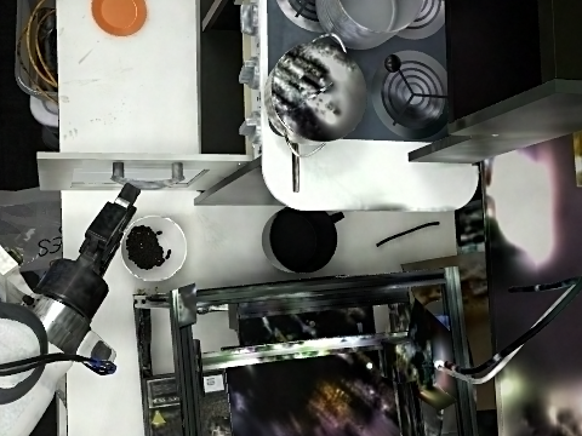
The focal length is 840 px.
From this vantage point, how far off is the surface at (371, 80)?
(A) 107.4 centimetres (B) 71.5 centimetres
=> (A)
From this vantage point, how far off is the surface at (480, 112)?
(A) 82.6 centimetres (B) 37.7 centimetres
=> (A)
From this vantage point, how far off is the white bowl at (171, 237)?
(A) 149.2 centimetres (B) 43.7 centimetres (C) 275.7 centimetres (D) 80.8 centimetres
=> (A)
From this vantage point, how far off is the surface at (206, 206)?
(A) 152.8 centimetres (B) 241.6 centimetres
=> (A)
